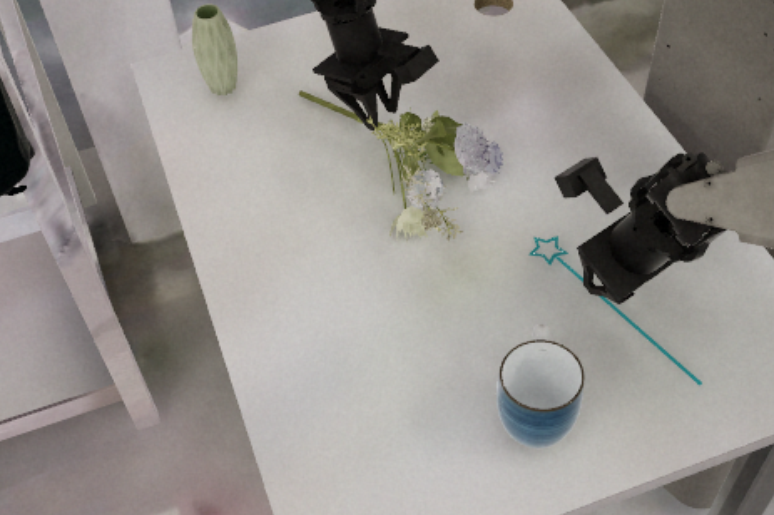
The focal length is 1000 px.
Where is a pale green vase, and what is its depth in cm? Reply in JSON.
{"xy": [224, 62], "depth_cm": 129.2}
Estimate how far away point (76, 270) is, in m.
1.51
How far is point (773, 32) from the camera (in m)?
1.13
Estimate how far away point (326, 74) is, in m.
1.17
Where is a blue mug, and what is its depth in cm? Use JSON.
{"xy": [539, 398], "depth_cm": 100.4}
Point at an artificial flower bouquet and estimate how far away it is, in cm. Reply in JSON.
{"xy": [463, 149], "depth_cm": 114.2}
